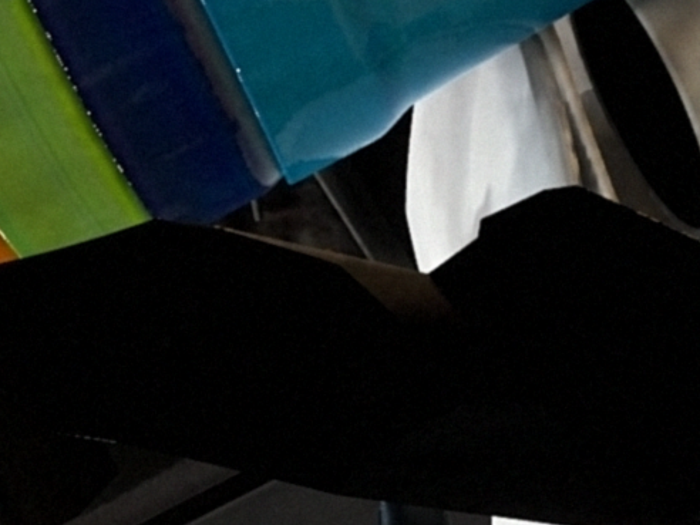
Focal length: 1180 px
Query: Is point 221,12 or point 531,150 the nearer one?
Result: point 221,12
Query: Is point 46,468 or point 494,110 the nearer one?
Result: point 494,110
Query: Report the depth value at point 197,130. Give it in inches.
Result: 9.2
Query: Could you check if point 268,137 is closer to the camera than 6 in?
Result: no
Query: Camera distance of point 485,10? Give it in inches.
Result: 9.7
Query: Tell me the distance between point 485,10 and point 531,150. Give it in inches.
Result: 1.9
